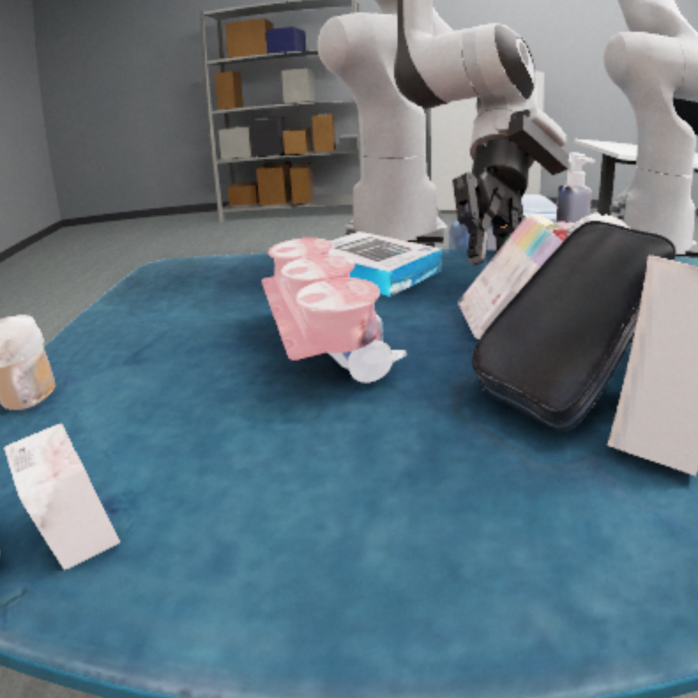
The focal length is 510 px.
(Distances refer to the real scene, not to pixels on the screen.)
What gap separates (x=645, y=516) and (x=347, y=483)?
213 millimetres

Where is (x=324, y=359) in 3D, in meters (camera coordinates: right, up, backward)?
(-0.025, -0.011, -0.514)

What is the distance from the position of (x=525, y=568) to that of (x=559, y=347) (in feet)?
0.612

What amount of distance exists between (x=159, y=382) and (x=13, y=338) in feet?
0.510

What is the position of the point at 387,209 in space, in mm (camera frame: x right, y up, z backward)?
(65, 234, -840)

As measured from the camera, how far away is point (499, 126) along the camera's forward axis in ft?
1.929

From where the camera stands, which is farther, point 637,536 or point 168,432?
point 168,432

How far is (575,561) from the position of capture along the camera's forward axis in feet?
0.907

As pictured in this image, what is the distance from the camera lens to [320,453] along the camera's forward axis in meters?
0.386

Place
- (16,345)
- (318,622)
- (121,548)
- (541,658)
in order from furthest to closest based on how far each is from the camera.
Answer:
(16,345) > (121,548) > (318,622) > (541,658)

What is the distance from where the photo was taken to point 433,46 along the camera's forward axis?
0.576 m

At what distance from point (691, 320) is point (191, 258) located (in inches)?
29.49

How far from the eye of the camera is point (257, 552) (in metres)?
0.301

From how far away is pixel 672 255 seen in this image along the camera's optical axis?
389 millimetres

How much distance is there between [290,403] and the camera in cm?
44.7

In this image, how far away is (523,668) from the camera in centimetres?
21.8

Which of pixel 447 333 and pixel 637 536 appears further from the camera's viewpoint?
pixel 447 333
